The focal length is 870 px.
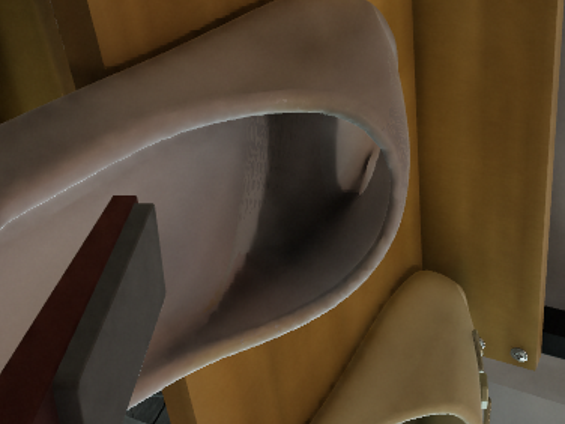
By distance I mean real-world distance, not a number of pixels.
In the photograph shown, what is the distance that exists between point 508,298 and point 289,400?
19.4 cm

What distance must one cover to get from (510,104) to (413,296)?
132mm

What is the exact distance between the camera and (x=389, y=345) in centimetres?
50.1

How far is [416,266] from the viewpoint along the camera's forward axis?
0.577 metres

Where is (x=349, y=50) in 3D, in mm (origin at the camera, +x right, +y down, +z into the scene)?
(23, -56, 298)

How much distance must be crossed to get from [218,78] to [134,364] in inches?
5.93

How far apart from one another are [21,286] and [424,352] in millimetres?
312

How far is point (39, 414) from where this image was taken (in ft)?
0.337

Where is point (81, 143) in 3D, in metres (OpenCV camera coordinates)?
(-0.050, -0.017, 0.224)

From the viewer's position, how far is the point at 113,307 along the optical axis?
11.9 cm

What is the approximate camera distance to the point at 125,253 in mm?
128

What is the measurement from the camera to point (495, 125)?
1.608 ft

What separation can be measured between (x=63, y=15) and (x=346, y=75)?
8.9 cm

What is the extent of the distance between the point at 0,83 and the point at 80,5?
0.479 metres

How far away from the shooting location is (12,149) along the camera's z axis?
8.53 inches

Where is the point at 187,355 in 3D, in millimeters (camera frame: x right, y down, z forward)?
(-29, 44, 282)

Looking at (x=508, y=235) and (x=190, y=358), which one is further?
(x=508, y=235)

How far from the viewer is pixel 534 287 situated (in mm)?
549

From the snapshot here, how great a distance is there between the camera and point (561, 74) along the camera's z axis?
20.01 inches
